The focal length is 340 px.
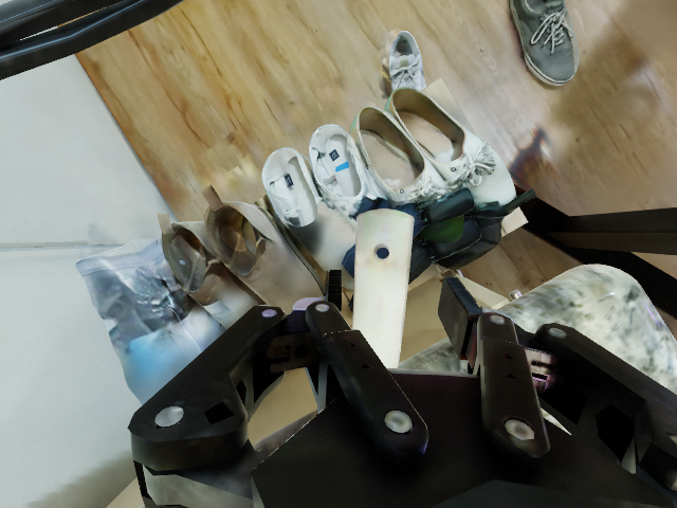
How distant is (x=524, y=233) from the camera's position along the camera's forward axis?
959 millimetres

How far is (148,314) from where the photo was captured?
0.46 m

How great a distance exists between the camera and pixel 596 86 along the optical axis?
914mm

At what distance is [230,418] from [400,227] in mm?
109

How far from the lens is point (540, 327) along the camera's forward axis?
0.391ft

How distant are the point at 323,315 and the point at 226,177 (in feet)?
3.42

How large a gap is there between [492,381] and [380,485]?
38 mm

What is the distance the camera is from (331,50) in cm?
99.9

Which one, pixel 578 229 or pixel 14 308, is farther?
pixel 578 229

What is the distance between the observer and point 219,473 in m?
0.07

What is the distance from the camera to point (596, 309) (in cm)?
15.8

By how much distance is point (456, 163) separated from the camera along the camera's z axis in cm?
48.5

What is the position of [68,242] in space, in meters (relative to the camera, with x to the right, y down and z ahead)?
(-0.535, -0.022, 0.664)

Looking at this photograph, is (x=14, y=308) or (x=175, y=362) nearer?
(x=175, y=362)

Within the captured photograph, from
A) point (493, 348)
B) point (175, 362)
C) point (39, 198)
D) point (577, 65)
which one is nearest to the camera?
point (493, 348)

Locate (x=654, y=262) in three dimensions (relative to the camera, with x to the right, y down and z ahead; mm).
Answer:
(866, 25, 920)

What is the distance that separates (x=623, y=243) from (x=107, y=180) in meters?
1.18
